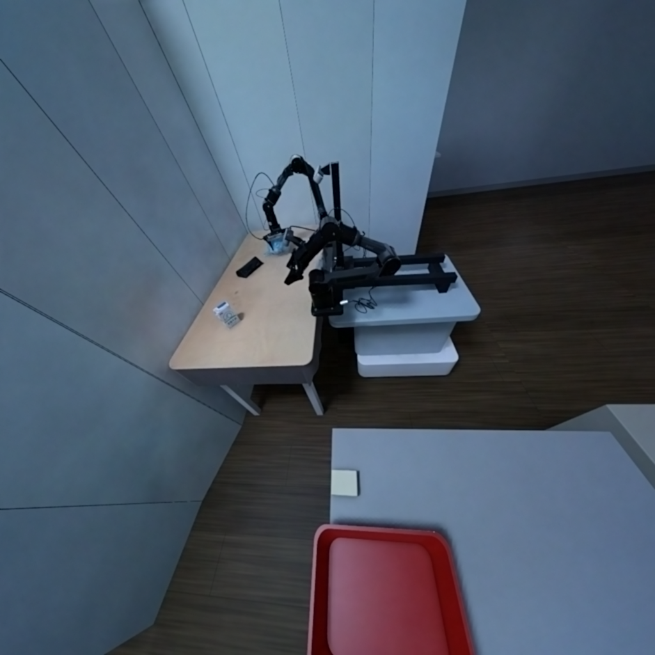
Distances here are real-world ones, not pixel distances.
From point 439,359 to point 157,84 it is 1.946 m.
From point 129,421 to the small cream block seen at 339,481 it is 0.783 m.
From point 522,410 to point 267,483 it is 1.559 m.
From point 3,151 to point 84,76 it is 0.396 m.
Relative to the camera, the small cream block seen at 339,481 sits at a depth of 0.516 m.
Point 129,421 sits 0.751 m from the camera.
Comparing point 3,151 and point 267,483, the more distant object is point 267,483.
